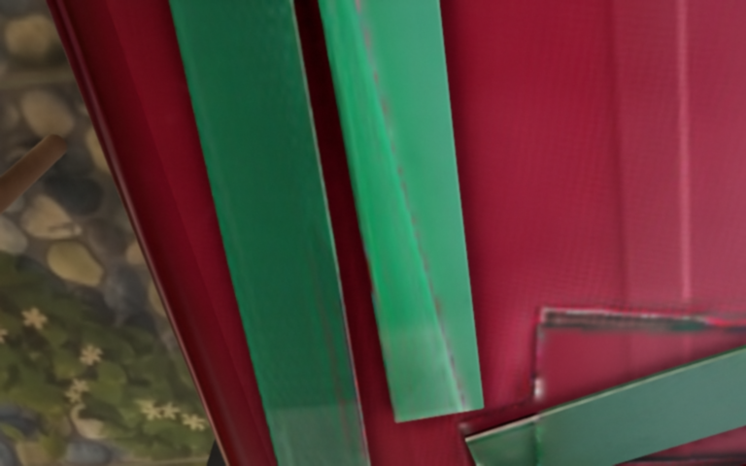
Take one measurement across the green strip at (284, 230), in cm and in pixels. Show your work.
Real size ≈ 1.7 cm
Edge pixels: (222, 241), (331, 222)
Size in the image = √((331 - 222)² + (241 - 222)²) = 111 px
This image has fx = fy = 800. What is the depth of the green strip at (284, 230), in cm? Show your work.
Distance = focal length · real size / size in the image = 800 · 1.7 / 111 = 12.3 cm
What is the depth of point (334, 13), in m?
0.106
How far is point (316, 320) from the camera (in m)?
0.130
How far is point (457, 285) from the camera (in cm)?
12.6
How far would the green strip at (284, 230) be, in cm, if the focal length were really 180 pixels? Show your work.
Distance = focal length · real size / size in the image = 180 · 1.7 / 111 = 2.8 cm
